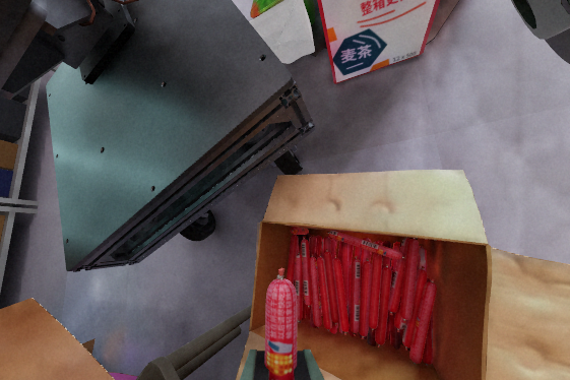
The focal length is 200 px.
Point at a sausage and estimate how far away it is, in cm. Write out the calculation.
Position in the image: (422, 280)
Edges: (405, 349), (423, 267)
Span in the image = sqrt((423 - 405)^2 + (349 - 267)^2) = 84 px
Physical span ≈ 15.1 cm
Distance = focal length * physical span / span in the image = 200 * 15.1 / 84 = 36.0 cm
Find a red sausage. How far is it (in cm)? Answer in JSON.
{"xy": [377, 247], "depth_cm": 39.4}
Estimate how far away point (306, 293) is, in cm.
44.0
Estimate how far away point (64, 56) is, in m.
0.410
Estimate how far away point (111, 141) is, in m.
0.399
